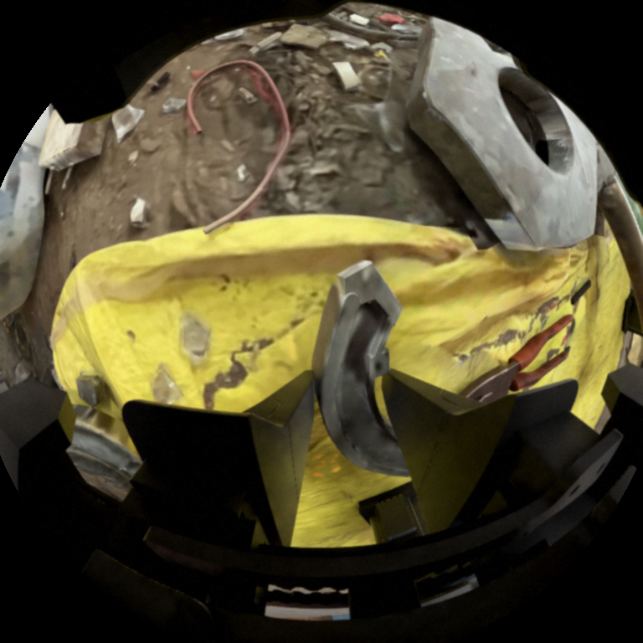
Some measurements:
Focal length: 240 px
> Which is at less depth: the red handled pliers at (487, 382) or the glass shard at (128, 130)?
The glass shard sits closer.
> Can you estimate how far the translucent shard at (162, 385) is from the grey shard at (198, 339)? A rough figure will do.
Around 4 centimeters.
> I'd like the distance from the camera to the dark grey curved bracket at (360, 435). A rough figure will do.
11 centimeters from the camera.
